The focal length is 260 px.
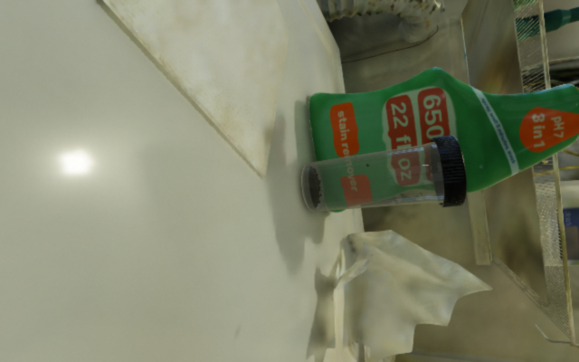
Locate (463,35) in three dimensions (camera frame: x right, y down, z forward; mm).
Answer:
(442, -368, 652)

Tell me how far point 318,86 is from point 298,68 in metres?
0.073

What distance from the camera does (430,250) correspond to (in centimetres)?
72.0

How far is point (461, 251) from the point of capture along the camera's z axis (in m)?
0.692

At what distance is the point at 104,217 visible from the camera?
6.6cm

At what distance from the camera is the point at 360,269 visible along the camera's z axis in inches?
9.37

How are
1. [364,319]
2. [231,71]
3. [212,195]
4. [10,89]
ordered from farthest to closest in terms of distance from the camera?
1. [364,319]
2. [231,71]
3. [212,195]
4. [10,89]

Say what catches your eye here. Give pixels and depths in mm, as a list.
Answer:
- crumpled off-white sheet (382, 319): 300 mm
- clear jar (402, 169): 172 mm

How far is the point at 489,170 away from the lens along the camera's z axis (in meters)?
0.205

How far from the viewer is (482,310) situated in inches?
26.92

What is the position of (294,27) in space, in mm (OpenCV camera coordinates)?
(5, -143, 240)

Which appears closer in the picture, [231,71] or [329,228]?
[231,71]

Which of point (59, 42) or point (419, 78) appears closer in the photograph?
point (59, 42)

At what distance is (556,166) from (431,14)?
0.427 metres

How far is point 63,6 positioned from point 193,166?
0.054m

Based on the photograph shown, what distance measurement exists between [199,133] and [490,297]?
86.7cm

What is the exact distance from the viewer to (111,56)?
72 mm

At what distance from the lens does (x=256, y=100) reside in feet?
0.487
